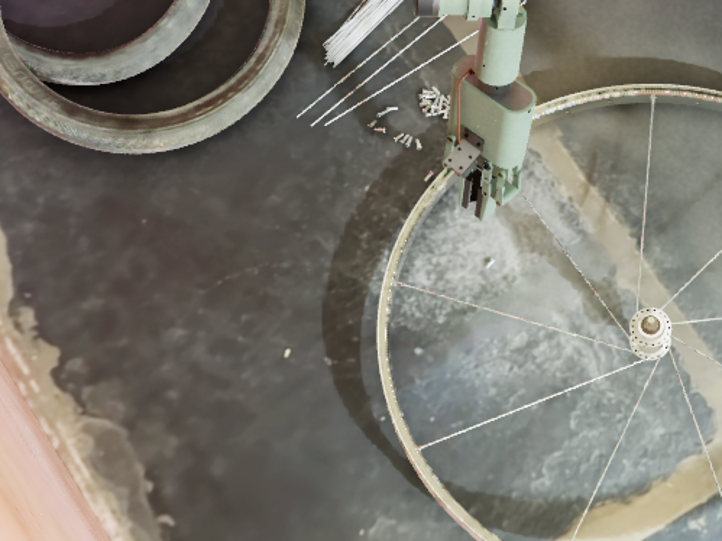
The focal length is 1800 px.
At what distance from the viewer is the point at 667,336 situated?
2.017 metres

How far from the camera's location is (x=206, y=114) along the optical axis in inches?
86.27

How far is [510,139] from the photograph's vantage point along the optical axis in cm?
193.6

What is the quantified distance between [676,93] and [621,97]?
0.214 feet

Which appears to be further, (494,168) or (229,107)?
(229,107)

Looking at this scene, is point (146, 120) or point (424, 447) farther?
point (146, 120)

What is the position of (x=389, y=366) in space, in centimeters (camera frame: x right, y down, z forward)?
(3.3, 11.1, 207.7)

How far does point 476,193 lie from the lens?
6.845 ft

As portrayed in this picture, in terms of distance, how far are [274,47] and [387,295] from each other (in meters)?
0.351

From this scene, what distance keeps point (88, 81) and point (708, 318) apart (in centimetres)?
80.9

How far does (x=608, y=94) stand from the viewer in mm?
2192

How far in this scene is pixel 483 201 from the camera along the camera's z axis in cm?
205.2

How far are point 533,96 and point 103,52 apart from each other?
0.601 metres

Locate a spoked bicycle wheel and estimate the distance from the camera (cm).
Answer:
[651,342], 201.7 cm

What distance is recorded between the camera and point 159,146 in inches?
86.34

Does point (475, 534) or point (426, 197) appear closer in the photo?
point (475, 534)

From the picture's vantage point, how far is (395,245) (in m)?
2.136

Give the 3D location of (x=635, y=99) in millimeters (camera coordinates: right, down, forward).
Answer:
(333, -208, 2199)
